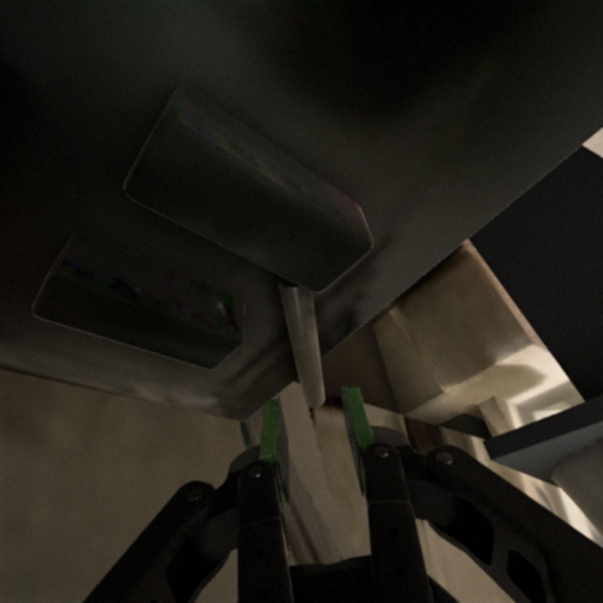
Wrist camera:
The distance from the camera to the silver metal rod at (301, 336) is 7 inches.
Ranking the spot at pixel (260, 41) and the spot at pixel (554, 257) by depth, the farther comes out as the spot at pixel (554, 257).
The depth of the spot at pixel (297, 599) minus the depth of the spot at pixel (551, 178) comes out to -9 inches.
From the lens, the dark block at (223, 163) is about 4 inches away.
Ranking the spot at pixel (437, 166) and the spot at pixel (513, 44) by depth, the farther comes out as the spot at pixel (437, 166).
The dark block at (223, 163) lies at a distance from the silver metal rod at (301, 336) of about 4 inches.
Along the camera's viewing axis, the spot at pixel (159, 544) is 4 inches out.
